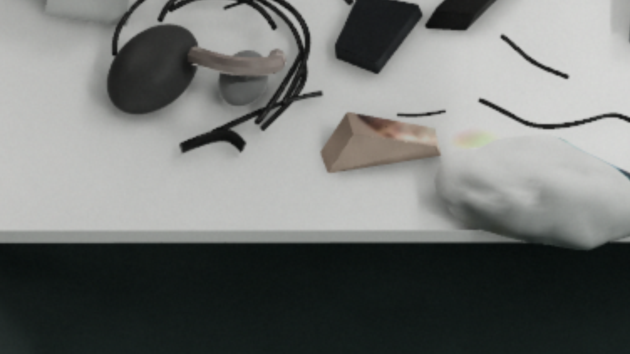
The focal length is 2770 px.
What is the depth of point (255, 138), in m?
3.549
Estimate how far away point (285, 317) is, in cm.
424.1
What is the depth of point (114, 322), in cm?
422.1
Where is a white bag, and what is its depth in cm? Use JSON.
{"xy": [523, 202], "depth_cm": 340.9}
